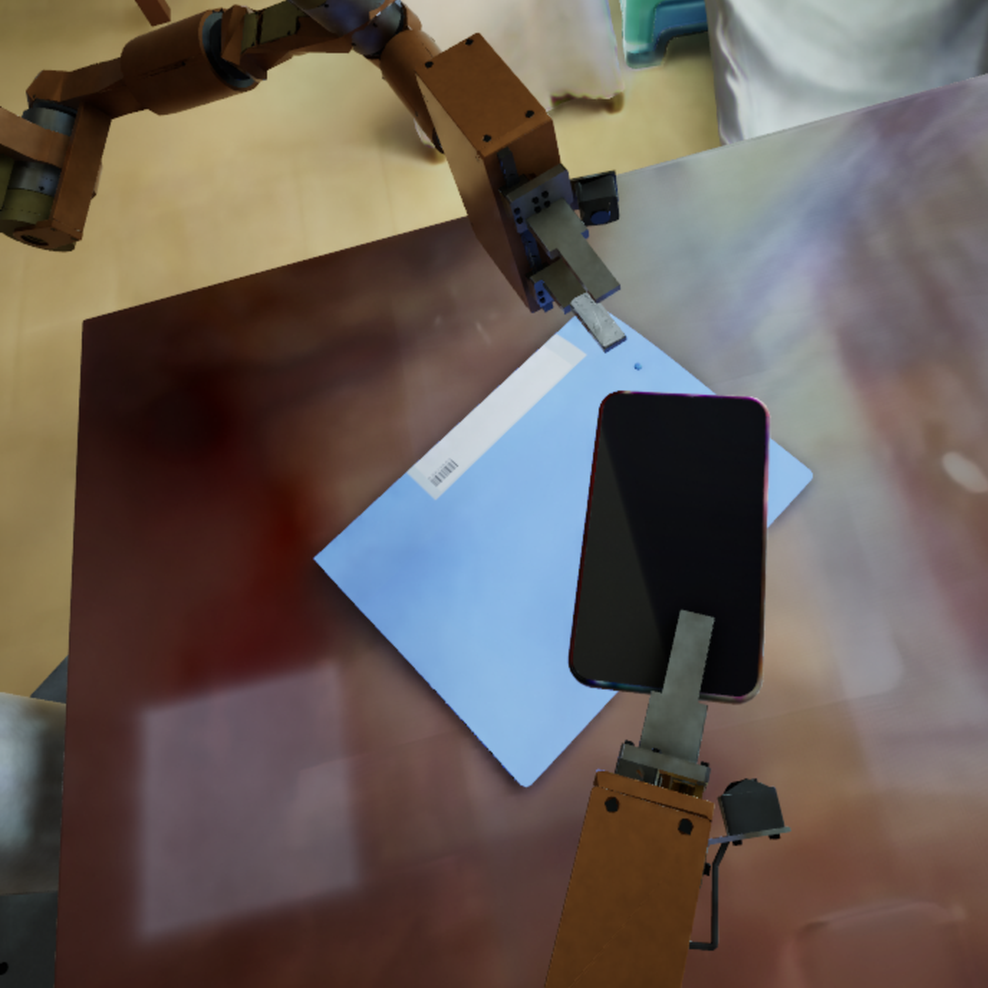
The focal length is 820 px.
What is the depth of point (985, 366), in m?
0.652
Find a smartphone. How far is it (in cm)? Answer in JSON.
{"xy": [632, 590], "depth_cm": 40.1}
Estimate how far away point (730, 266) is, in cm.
72.6
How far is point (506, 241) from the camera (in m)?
0.505
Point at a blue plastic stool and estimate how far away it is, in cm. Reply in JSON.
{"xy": [659, 56], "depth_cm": 187.7}
